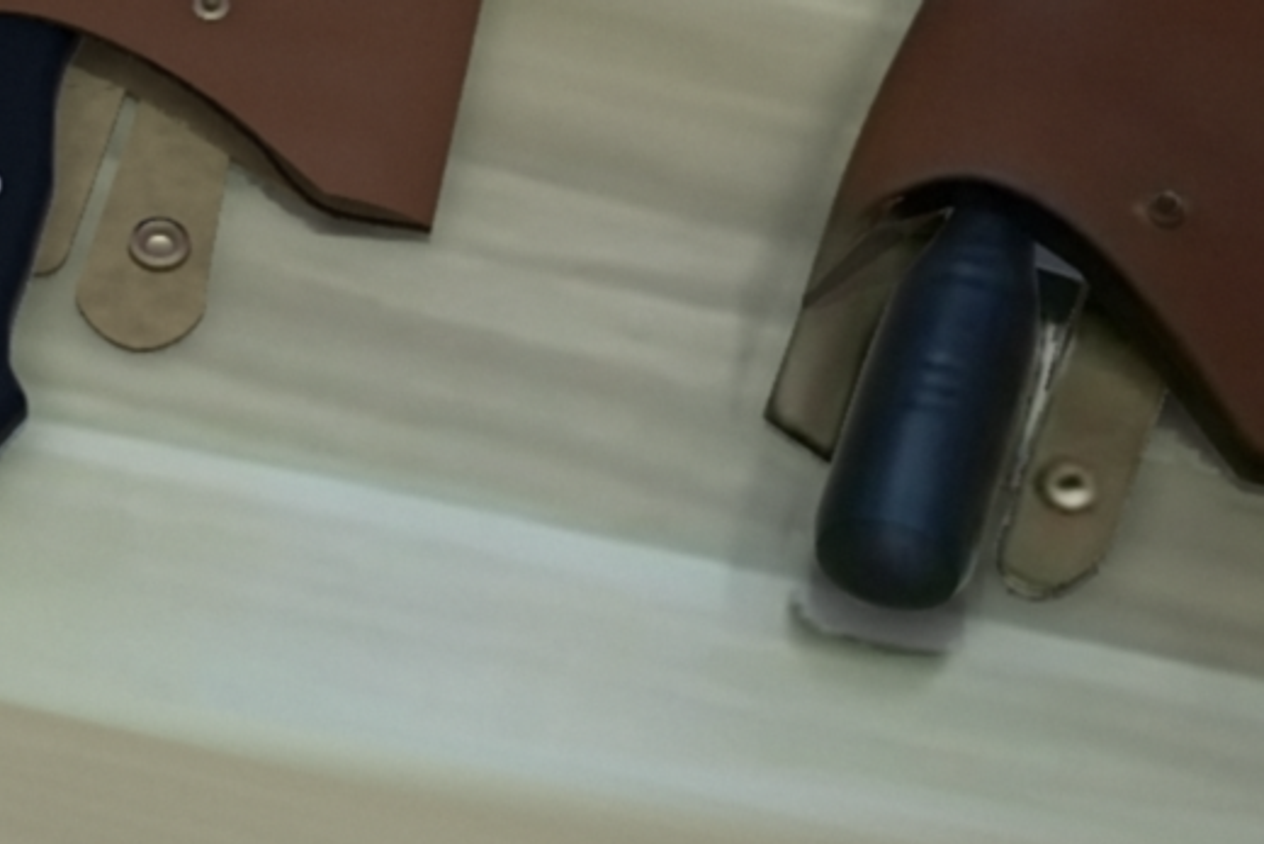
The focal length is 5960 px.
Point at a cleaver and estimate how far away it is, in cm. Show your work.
Pixel: (973, 324)
Edges: (858, 377), (1013, 437)
Size in the image = sqrt((1013 - 858)^2 + (437 - 377)^2) = 166 px
Actual size: about 3.2 cm
Depth = focal length * actual size / size in the image = 5960 * 3.2 / 166 = 114.9 cm
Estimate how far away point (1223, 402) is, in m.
1.159
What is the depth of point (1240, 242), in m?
1.172
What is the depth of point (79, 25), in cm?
119.9
